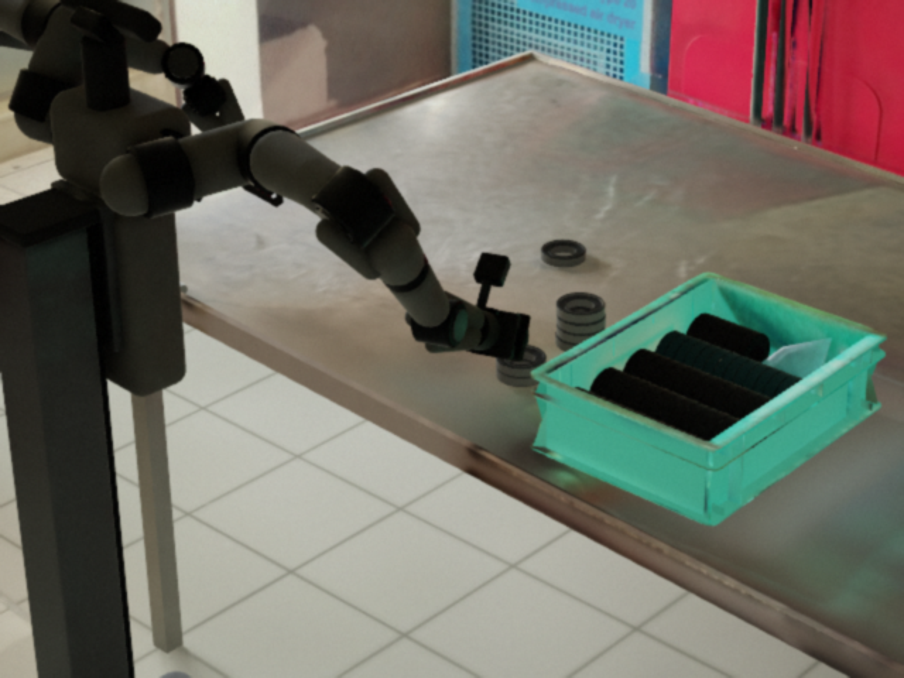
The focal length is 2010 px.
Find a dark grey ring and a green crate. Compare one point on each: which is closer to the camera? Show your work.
Dark grey ring: at (584, 318), depth: about 300.3 cm
Green crate: at (712, 469), depth: about 255.7 cm
Compare the depths: 255.7 < 300.3
Answer: green crate
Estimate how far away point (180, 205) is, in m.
2.604
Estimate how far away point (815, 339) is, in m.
2.888
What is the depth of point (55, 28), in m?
2.759
